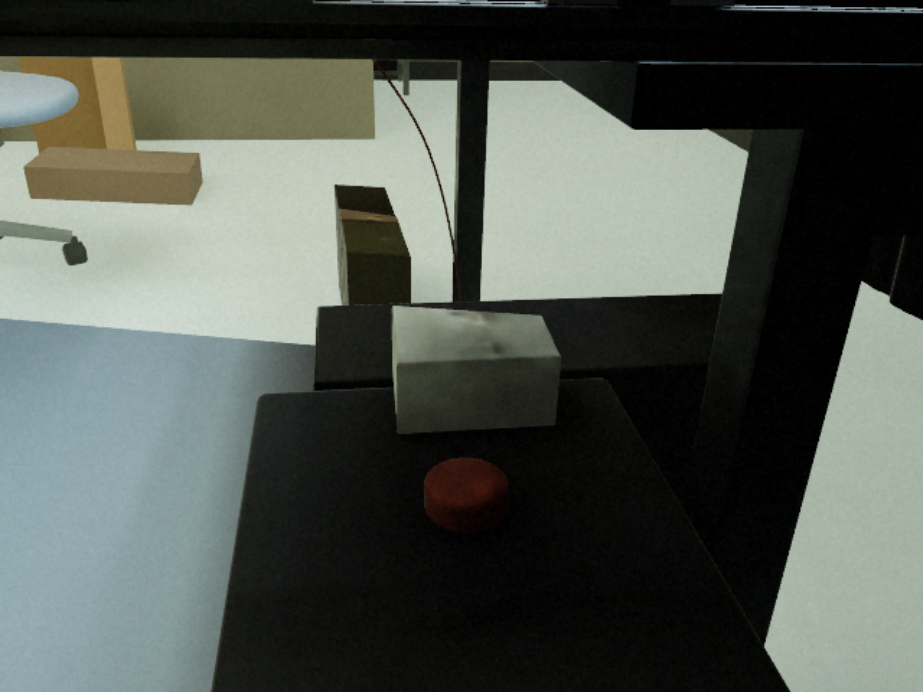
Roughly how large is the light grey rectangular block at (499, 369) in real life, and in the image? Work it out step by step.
Physical size ~ 10.9 cm
Endpoints: (392, 369), (561, 369)
Size in the image = 561 - 392 = 169 px
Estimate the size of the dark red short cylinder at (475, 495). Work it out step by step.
Physical size ~ 4.6 cm
Endpoints: (424, 495), (507, 495)
Size in the image = 507 - 424 = 83 px
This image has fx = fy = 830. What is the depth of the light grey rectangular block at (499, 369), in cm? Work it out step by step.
Depth = focal length * physical size / size in the image = 830 * 10.9 / 169 = 53.5 cm
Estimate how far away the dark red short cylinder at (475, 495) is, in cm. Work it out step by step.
Depth = focal length * physical size / size in the image = 830 * 4.6 / 83 = 46.0 cm
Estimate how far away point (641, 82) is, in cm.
33.2
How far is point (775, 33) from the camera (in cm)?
33.9
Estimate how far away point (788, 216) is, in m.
0.396
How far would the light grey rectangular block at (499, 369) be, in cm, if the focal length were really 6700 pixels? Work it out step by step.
Depth = focal length * physical size / size in the image = 6700 * 10.9 / 169 = 432.1 cm
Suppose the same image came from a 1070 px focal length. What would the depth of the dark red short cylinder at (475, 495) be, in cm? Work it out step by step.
Depth = focal length * physical size / size in the image = 1070 * 4.6 / 83 = 59.3 cm
